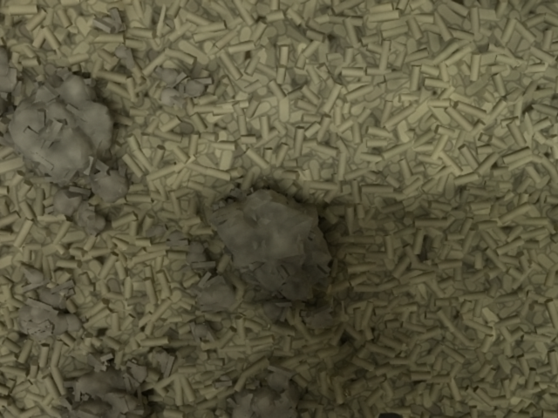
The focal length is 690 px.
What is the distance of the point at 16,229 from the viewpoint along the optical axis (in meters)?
0.180

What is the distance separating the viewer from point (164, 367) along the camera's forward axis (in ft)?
0.622

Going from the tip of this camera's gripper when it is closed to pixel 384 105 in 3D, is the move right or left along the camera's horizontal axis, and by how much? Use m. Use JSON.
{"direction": "right", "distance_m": 0.031}

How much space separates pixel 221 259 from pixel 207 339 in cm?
2.4

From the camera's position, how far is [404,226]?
0.612ft

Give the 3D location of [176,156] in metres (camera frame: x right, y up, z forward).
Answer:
(-0.026, 0.013, 0.175)

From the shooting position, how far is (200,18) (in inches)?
6.59

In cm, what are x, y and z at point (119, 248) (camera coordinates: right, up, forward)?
(-4.2, -1.1, 18.4)

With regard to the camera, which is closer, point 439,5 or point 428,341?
point 439,5

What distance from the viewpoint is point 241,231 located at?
16.6cm

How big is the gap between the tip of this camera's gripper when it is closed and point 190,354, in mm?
82

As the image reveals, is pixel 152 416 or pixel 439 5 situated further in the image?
pixel 152 416

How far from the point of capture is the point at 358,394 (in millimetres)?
198

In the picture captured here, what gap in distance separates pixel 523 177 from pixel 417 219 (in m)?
0.030

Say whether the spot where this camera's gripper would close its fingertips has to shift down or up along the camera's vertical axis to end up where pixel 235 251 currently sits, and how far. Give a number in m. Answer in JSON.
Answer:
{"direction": "up", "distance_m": 0.029}

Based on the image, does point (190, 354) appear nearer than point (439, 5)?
No

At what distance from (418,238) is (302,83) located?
2.03 inches

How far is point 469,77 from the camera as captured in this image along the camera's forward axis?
0.174m

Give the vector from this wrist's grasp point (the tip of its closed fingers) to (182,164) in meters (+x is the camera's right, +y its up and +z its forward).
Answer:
(-0.020, 0.051, 0.063)

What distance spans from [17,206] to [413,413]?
0.406ft

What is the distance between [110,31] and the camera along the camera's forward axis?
16.2 centimetres

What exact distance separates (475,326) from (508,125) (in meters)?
0.056

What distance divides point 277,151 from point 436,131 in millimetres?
41

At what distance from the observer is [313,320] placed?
188mm

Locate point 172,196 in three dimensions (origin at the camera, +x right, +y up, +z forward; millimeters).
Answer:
(-27, 3, 177)
